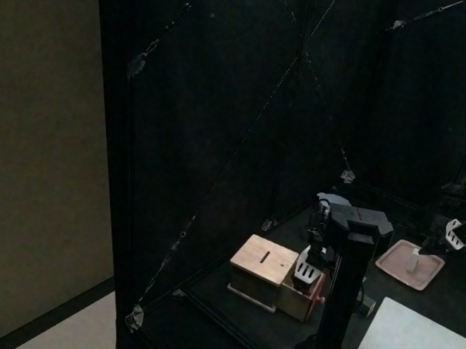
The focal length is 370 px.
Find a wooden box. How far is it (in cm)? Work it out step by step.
Location: (254, 261)
Opposite edges: (262, 308), (292, 251)
Apparent size = √((292 − 262)² + (308 − 251)²) = 64 px
Real size ≈ 18.1 cm
Depth = focal length × real size / apparent size = 370 × 18.1 / 64 = 104.6 cm
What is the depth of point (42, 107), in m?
1.36
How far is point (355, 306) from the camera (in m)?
1.03
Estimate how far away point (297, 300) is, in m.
0.96
